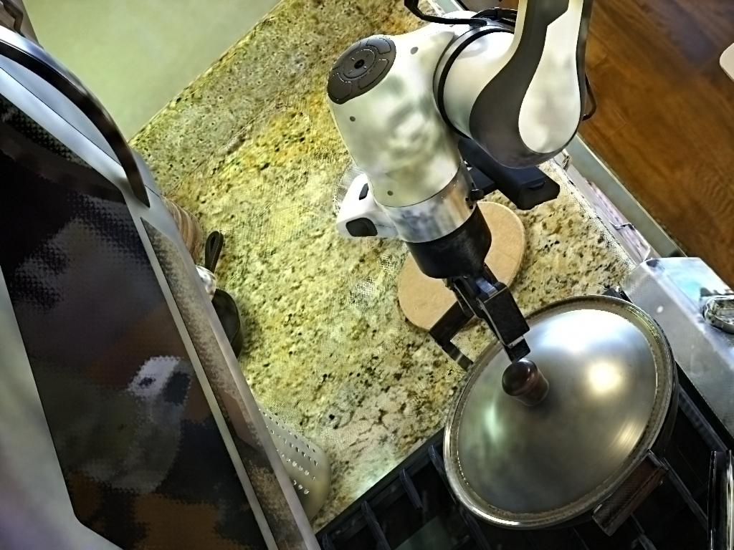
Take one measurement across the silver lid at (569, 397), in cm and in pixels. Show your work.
Real size ≈ 26.9 cm
Endpoints: (467, 510), (646, 313)
Apparent size = √((646 - 467)² + (510 - 313)²) = 266 px
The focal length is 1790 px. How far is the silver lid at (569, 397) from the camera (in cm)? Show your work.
Distance = focal length · real size / apparent size = 1790 · 26.9 / 266 = 181.0 cm
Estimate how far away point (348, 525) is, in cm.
202.2
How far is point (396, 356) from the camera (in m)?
2.152
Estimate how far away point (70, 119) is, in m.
1.559
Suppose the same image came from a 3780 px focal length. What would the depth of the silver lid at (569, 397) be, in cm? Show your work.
Distance = focal length · real size / apparent size = 3780 · 26.9 / 266 = 382.3 cm
